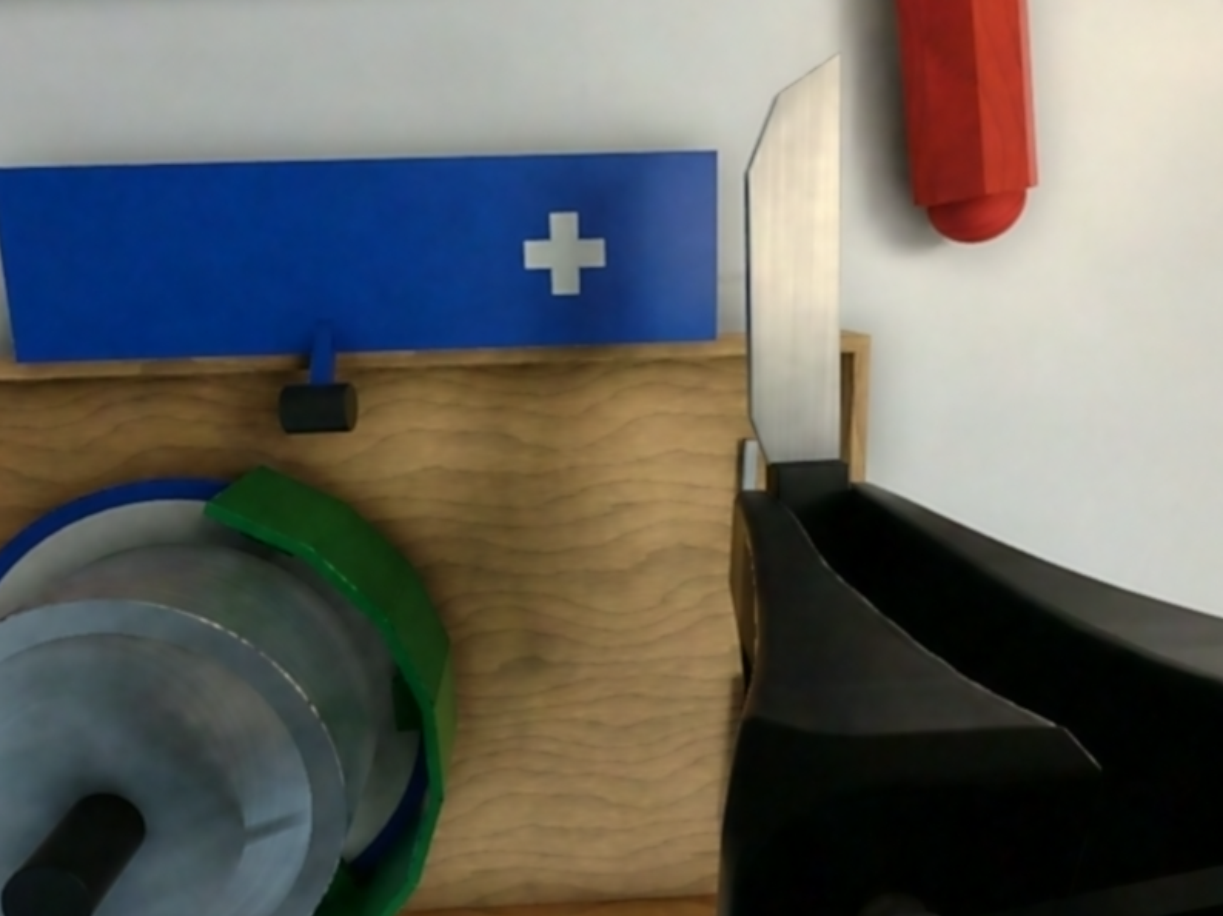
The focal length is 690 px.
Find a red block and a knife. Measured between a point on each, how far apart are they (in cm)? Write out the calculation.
Red block: at (943, 11), depth ≈ 15.1 cm
Knife: at (801, 454), depth ≈ 11.7 cm
Difference across the image ≈ 10.2 cm
Depth difference = 15.1 - 11.7 = 3.4 cm
Total distance = √(difference across the image² + depth difference²) = √(10.2² + 3.4²) = 10.8 cm
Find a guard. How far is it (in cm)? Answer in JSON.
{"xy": [361, 901], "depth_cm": 17.7}
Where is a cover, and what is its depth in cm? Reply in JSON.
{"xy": [213, 736], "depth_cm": 14.0}
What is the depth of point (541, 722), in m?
0.193
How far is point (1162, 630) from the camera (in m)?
0.066
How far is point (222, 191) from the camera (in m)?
0.153
